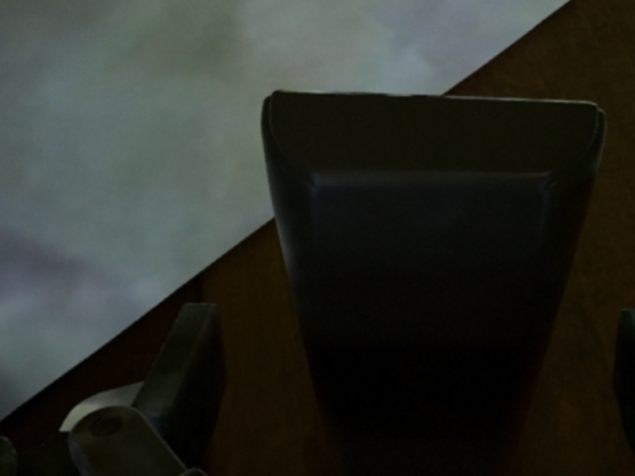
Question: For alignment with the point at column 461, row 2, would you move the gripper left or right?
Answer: Right, I think.

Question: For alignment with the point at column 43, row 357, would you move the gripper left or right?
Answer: Left, I think.

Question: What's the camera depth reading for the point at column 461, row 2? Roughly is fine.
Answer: Around 40 cm.

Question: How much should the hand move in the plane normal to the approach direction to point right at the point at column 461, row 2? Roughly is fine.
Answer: It's 2 cm right and 3 cm up in the gripper's frame.

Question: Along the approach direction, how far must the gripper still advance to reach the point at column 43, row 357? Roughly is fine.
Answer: 7 cm forward.

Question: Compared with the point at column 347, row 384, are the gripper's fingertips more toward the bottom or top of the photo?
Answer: The gripper's fingertips are nearer the top of the photo than the point at column 347, row 384.

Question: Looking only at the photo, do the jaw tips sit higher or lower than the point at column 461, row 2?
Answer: The jaw tips are lower in the photo.

